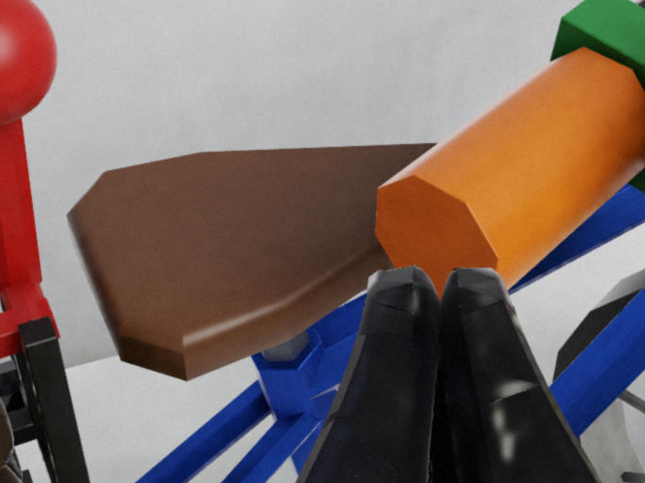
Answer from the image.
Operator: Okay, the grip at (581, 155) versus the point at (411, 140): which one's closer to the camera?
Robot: The grip at (581, 155)
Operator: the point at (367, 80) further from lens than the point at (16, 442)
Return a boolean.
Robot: True
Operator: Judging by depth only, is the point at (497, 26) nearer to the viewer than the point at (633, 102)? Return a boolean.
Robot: False
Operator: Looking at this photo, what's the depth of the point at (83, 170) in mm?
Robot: 505 mm
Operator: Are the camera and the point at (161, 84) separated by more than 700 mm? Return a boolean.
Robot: False
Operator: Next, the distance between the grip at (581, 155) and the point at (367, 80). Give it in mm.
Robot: 325 mm
